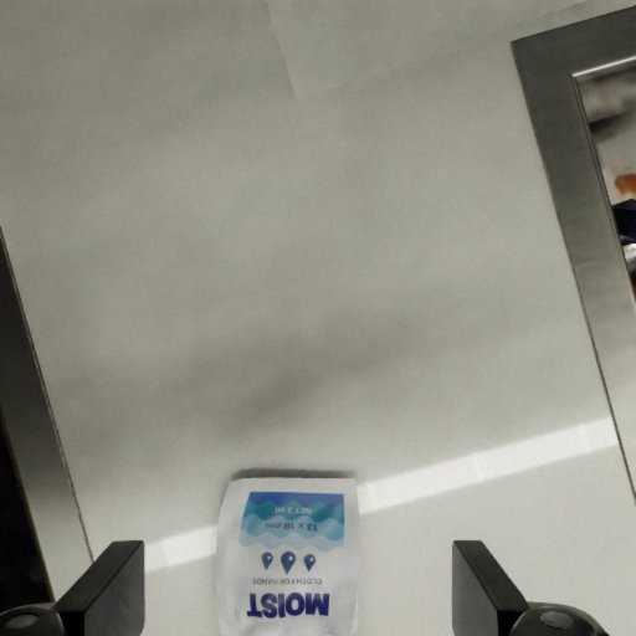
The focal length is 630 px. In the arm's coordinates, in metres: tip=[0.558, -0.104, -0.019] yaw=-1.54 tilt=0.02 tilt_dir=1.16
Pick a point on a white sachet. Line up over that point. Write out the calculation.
White sachet: pixel (295, 579)
Where the gripper would land: (307, 506)
Error right in the picture ≈ -0.004 m
Error up in the picture ≈ -0.024 m
Picture right, in the arm's axes = (cos(yaw), sin(yaw)) = (cos(-1.54), sin(-1.54)) = (0.031, -1.000)
Picture up, in the arm's axes = (-sin(yaw), cos(yaw)) = (1.000, 0.031)
Move = error right * picture right + error up * picture up = -0.004 * (0.031, -1.000) + (-0.024) * (1.000, 0.031) = (-0.024, 0.003) m
Target = tip + move = (0.558, -0.104) + (-0.024, 0.003) = (0.534, -0.101) m
Length of the move = sqrt((-0.024)^2 + 0.003^2) = 0.024 m
Already lined up (within 0.02 m)? 0.024 >= 0.02, so no
